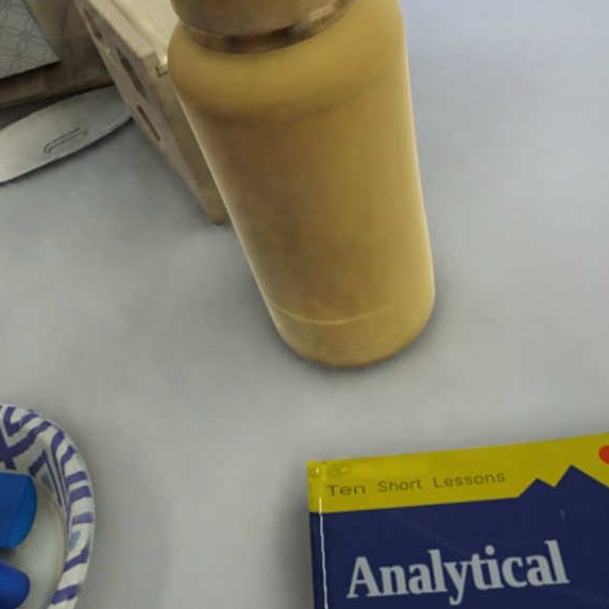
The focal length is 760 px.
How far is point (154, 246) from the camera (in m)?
0.50
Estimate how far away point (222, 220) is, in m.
0.49
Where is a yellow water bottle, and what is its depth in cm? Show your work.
Location: (306, 220)
Opposite edges: (225, 206), (416, 148)
Apparent size = sqrt((416 - 225)^2 + (206 - 148)^2) = 200 px
Physical size: about 8.4 cm
Distance = focal length * physical size / apparent size = 760 * 8.4 / 200 = 31.9 cm
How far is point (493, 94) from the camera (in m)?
0.50
